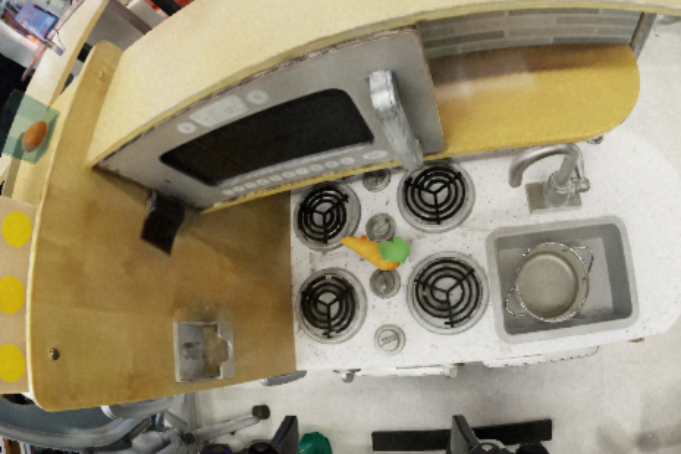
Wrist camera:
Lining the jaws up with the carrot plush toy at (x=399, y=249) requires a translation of thirty-eight millimetres right and one hundred twenty-two millimetres up.
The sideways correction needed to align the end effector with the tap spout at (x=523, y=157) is one hundred seventy-one millimetres right.
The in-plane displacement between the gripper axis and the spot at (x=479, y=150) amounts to one hundred three millimetres right and two hundred eight millimetres up.
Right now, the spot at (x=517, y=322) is four hundred fifty millimetres from the gripper tips.
